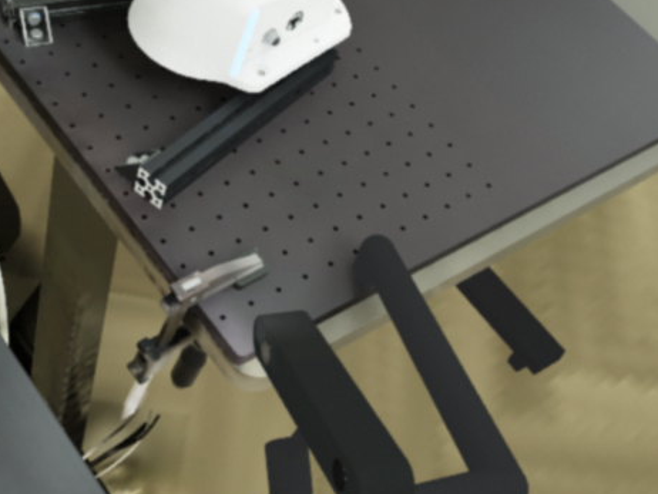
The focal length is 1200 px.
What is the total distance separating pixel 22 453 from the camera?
0.93 metres

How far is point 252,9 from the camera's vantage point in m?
1.05

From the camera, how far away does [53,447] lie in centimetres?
93.4

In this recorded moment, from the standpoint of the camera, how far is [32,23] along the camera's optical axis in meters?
1.13

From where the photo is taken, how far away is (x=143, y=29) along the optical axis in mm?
1103

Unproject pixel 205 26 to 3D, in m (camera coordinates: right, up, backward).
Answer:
(-0.111, 0.199, -1.069)

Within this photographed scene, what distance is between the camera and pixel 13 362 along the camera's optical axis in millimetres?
971

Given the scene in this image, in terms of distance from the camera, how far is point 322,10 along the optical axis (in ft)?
3.81

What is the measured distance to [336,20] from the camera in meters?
1.19

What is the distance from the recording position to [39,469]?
920 millimetres
